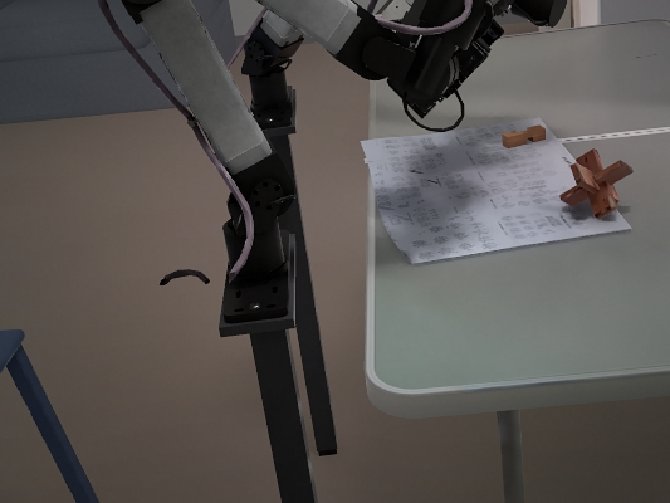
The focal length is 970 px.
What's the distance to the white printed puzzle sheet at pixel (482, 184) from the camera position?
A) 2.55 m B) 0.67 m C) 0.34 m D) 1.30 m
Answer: D) 1.30 m
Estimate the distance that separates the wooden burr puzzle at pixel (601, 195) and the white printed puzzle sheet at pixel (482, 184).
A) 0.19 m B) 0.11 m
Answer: A) 0.19 m
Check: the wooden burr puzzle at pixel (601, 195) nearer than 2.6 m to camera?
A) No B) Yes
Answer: B) Yes
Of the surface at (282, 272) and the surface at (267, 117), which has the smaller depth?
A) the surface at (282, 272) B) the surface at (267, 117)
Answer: A) the surface at (282, 272)
